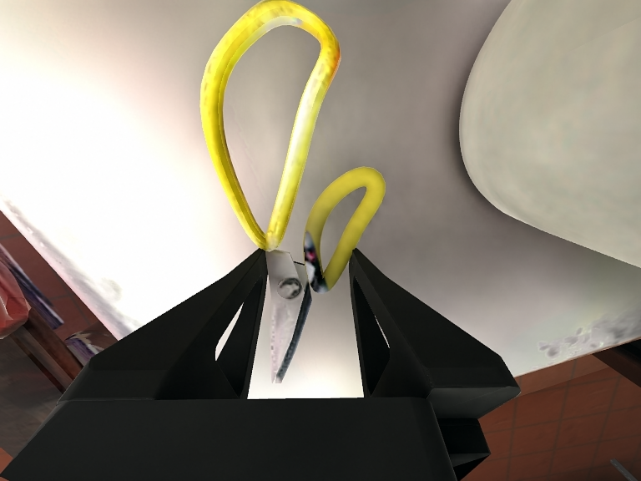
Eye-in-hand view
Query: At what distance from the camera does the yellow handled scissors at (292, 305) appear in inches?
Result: The yellow handled scissors at (292, 305) sits about 4.9 inches away.
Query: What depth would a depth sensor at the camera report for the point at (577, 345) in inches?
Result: Maybe 8.1 inches.
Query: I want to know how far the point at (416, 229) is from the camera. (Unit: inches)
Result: Depth: 6.4 inches.
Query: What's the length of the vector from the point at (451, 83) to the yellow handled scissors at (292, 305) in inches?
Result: It comes to 6.3 inches.
